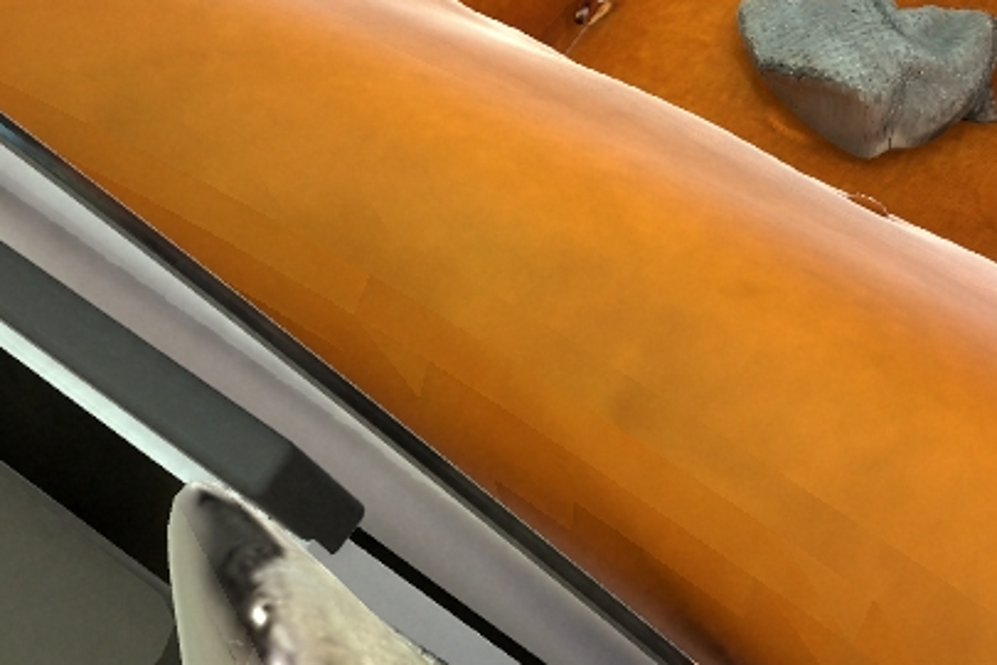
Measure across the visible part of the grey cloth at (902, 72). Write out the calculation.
Physical size ≈ 15.2 cm
Edges: (758, 72), (993, 72)
Size in the image = 993 − 758 = 235 px
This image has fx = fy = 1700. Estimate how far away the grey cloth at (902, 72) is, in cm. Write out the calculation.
Distance = focal length × physical size ÷ size in the image = 1700 × 15.2 ÷ 235 = 110.0 cm
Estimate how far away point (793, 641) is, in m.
0.55
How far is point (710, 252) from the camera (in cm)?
60.8
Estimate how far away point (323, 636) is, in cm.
47.4
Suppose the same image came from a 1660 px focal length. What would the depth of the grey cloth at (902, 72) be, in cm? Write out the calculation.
Distance = focal length × physical size ÷ size in the image = 1660 × 15.2 ÷ 235 = 107.4 cm
